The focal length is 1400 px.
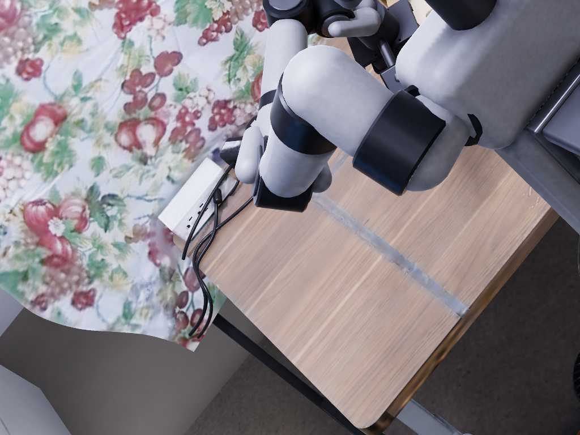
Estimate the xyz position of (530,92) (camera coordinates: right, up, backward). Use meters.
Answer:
(0.249, 0.130, -1.451)

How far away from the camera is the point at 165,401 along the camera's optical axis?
12.365 feet

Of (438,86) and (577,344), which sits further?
(577,344)

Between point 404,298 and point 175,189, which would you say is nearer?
point 404,298

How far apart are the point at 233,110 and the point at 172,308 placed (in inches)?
14.69

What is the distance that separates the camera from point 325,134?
1449 mm

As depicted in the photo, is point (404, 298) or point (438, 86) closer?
point (438, 86)

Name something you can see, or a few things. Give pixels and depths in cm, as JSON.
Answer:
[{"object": "black power adapter", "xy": [232, 154], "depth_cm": 241.8}]

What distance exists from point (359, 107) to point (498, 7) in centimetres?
17.2

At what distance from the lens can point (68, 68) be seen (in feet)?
7.534

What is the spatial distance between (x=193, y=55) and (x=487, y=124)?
1.040 m

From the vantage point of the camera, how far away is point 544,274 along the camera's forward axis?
308.7cm

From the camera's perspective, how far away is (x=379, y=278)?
2.055 meters

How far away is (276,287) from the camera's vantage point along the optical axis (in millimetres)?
2211

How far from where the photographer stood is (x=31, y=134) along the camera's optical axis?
231.4 centimetres

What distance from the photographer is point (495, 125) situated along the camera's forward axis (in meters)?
1.447

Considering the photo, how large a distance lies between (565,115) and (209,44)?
3.532 feet

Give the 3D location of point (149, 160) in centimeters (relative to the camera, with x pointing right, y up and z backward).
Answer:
(-24.4, 10.0, -243.9)
